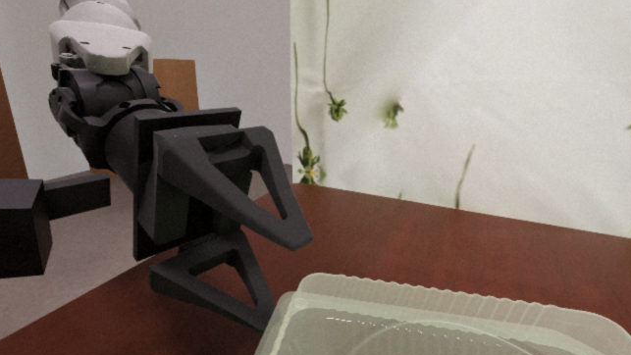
Question: Need depth of the point at (100,311) from the camera. Tell me briefly.
Answer: Roughly 27.3 cm.

Question: Guess how far the point at (608,252) is from the lens. Answer in a sentence.
Answer: The point at (608,252) sits about 39.7 cm away.

Question: Quick check: how far is the point at (26,239) from the point at (547,259)? Tell me briefly.
Answer: ~45.3 cm

Question: Depth check: which is nearer the camera, the point at (201,134) or the point at (556,271)? Tell me briefly.
Answer: Should be the point at (201,134).

Question: I need the depth offset of the point at (547,259) relative to the point at (26,239), please. Answer in a sentence.
Answer: It's 23.5 cm farther away.

Question: What's the z-distance of the point at (13,200) from the camera? Answer in a sentence.
Answer: It's 13.6 cm away.

